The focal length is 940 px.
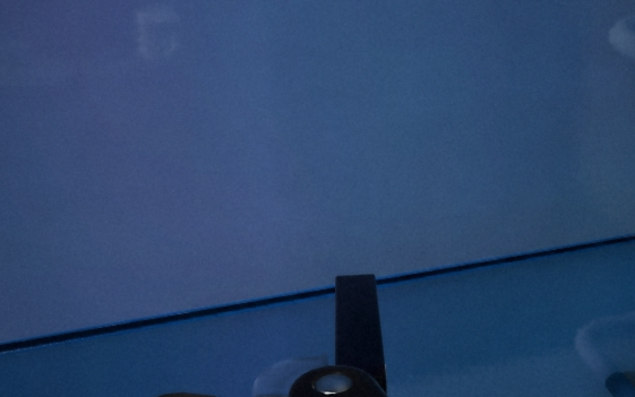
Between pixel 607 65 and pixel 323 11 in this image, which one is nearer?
pixel 323 11

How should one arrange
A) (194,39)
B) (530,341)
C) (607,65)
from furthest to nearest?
(530,341) > (607,65) > (194,39)

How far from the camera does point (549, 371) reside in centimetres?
28.5

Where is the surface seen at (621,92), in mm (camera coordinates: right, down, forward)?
(79, -27, 243)

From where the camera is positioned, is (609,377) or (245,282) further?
(609,377)

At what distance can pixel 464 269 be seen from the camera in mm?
260

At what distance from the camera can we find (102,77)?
20.8 centimetres

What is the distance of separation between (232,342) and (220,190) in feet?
0.15

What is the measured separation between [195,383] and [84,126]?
8.1 cm

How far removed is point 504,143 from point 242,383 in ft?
0.32

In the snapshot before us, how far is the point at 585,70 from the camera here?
0.781ft

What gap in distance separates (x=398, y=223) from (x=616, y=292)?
78 millimetres

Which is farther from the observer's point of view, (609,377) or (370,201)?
(609,377)

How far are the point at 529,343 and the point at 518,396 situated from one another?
0.02m

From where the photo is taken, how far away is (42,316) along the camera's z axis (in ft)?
0.76

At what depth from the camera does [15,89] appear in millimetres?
205

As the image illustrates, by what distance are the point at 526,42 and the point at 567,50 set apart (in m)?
0.01

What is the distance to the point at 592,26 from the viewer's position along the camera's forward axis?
0.23 metres

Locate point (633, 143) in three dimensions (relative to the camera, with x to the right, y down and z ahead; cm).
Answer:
(8.4, -1.5, 25.2)

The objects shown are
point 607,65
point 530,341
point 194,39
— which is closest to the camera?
point 194,39

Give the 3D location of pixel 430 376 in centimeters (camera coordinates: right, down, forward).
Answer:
(3.3, 5.2, 27.4)

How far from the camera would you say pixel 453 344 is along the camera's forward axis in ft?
0.89

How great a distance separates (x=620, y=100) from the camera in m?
0.24
